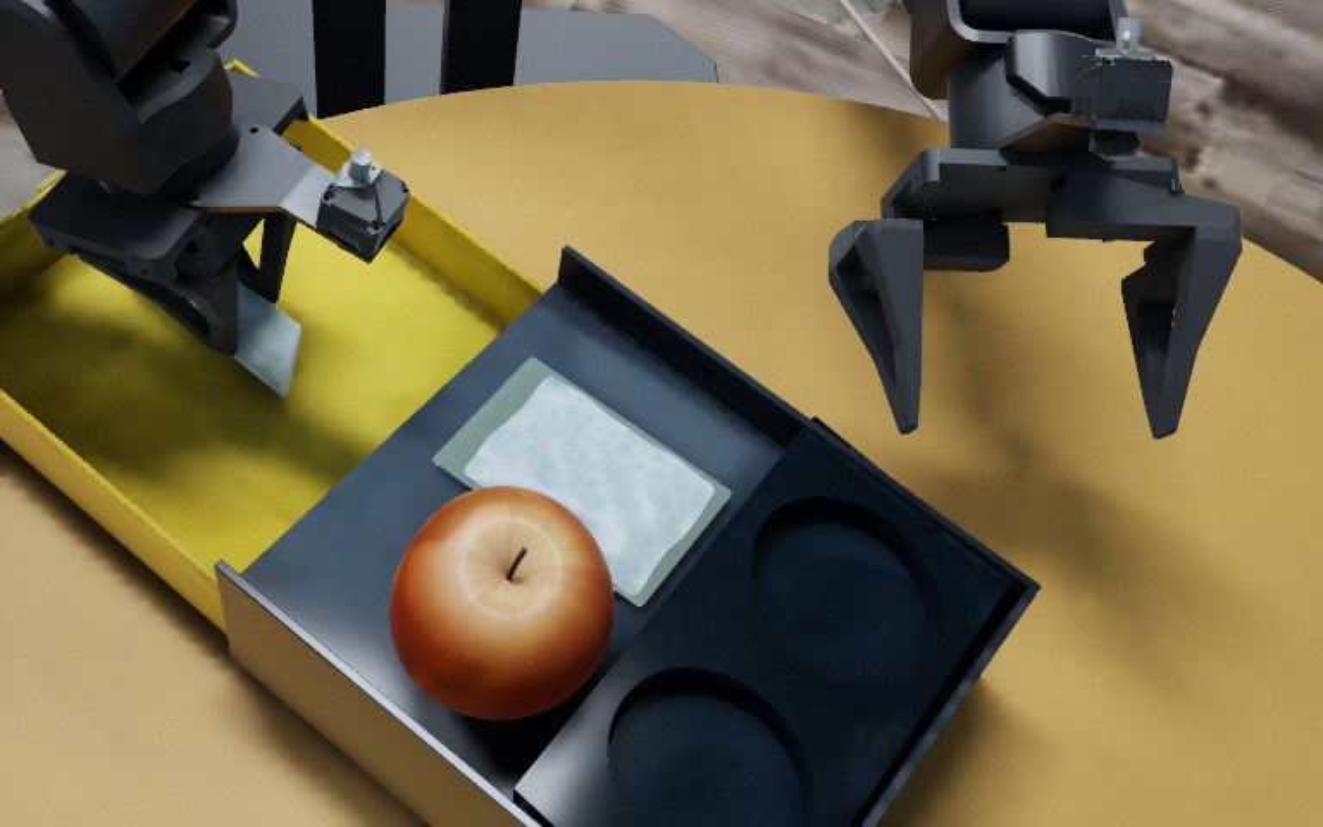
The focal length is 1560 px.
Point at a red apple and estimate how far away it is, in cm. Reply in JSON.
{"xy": [521, 605], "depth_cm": 52.7}
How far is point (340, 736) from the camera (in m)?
0.605
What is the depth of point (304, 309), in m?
0.720
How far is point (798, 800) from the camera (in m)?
0.572
